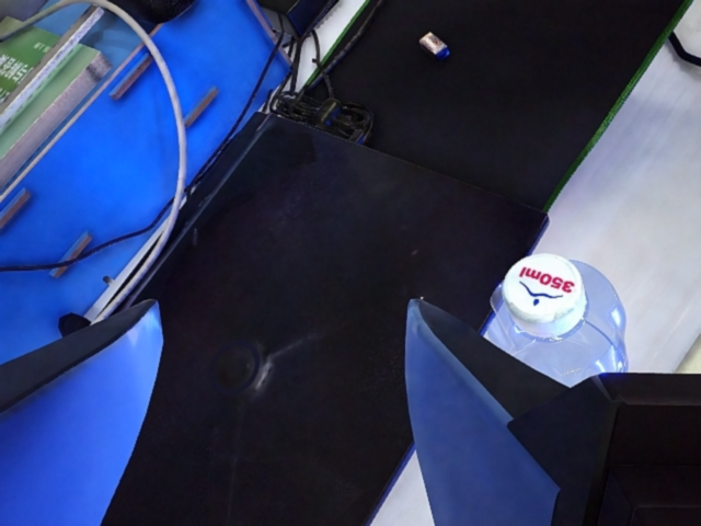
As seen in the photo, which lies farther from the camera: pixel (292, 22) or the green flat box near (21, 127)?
pixel (292, 22)
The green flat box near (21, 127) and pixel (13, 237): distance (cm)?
7.9
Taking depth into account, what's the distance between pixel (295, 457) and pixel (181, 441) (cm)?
7.9
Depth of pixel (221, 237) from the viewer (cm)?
46.0
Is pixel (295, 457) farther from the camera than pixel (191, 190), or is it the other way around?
pixel (191, 190)
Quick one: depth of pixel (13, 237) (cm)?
45.7
